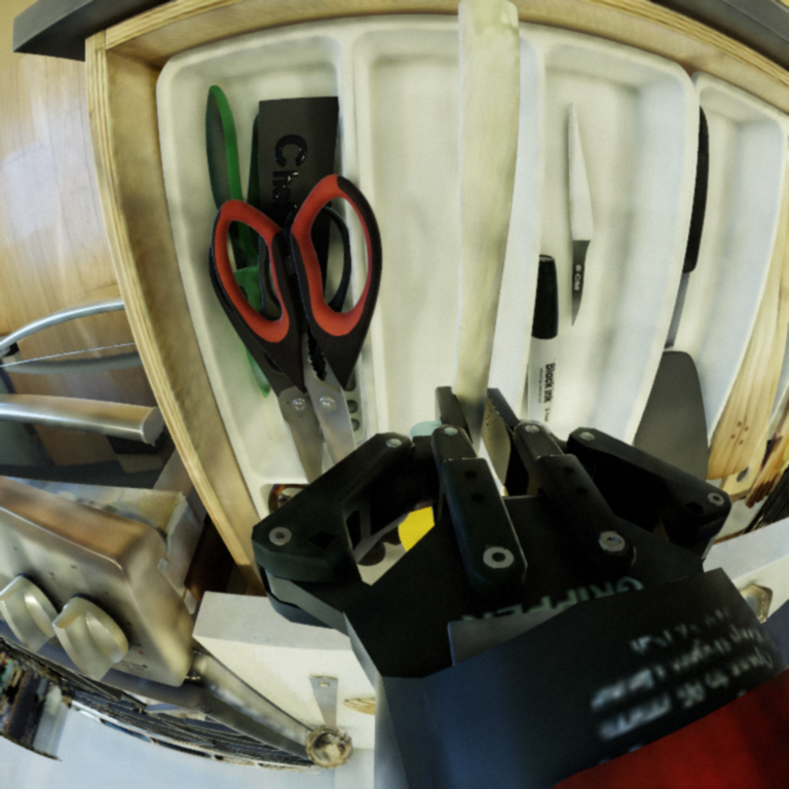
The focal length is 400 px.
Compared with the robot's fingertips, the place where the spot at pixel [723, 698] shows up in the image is lower.
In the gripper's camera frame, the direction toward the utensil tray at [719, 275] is up.
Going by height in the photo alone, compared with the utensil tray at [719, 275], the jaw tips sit lower.
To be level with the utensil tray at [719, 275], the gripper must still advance 8.7 centimetres.
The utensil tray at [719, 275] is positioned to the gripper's right.
